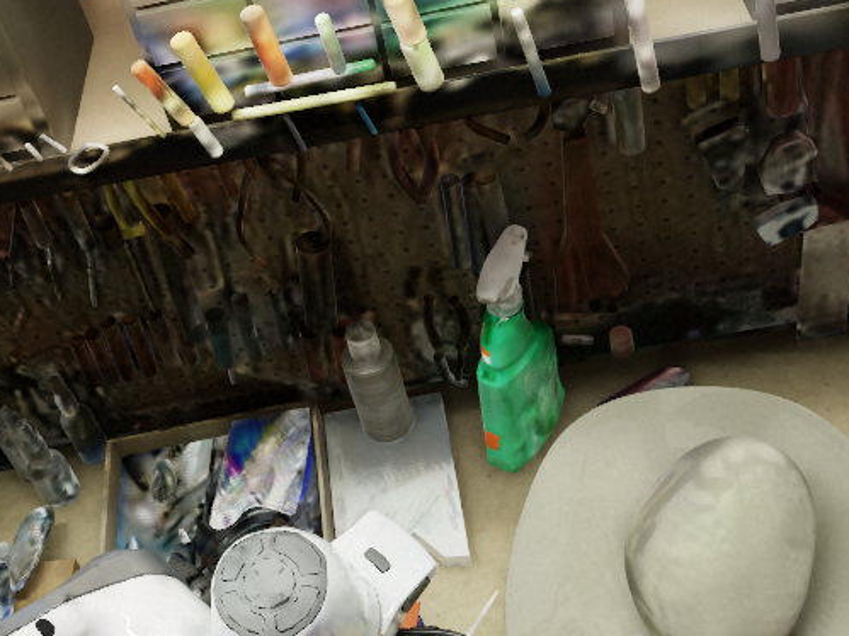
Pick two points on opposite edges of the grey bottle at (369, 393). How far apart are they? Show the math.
Real size ≈ 5.5 cm
Opposite edges: (352, 398), (402, 384)
Size in the image = sqrt((402 - 352)^2 + (398 - 384)^2) = 52 px
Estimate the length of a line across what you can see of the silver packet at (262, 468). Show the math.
Real size ≈ 9.6 cm
Opposite edges: (221, 468), (310, 468)
Size in the image = 310 - 221 = 89 px
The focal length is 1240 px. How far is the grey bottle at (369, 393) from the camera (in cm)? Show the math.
Depth = focal length * real size / size in the image = 1240 * 5.5 / 52 = 131.2 cm
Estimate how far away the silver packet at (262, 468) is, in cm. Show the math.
Depth = focal length * real size / size in the image = 1240 * 9.6 / 89 = 133.8 cm
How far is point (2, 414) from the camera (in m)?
1.360
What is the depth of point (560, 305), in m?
1.269
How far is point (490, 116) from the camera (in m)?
1.131
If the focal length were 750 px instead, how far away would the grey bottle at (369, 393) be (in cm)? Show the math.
Depth = focal length * real size / size in the image = 750 * 5.5 / 52 = 79.3 cm
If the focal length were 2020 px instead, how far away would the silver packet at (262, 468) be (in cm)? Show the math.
Depth = focal length * real size / size in the image = 2020 * 9.6 / 89 = 217.9 cm
